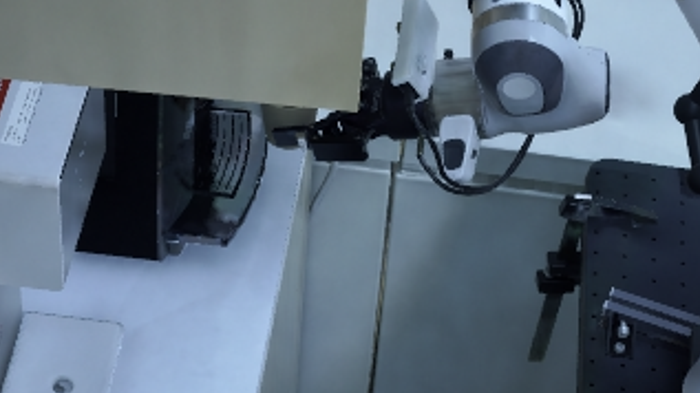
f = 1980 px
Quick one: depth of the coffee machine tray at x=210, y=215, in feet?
6.8 feet.

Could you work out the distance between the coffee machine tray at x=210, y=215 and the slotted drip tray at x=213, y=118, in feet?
0.5 feet.

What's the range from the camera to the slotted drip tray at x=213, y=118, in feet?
7.2 feet.

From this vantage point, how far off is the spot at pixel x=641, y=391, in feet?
6.3 feet.

